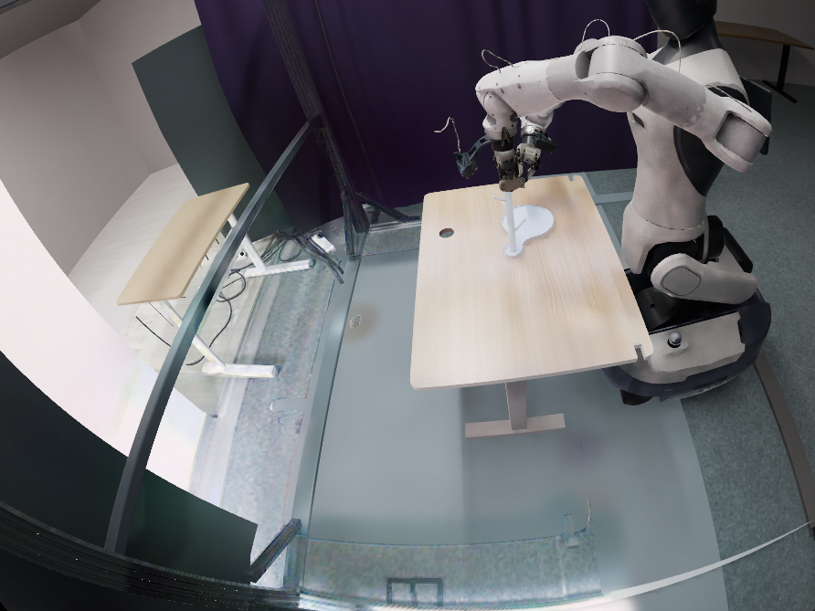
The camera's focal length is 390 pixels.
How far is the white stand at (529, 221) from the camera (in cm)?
130.0
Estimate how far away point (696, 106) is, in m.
0.542
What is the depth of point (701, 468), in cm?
109.2
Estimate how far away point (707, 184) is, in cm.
82.3
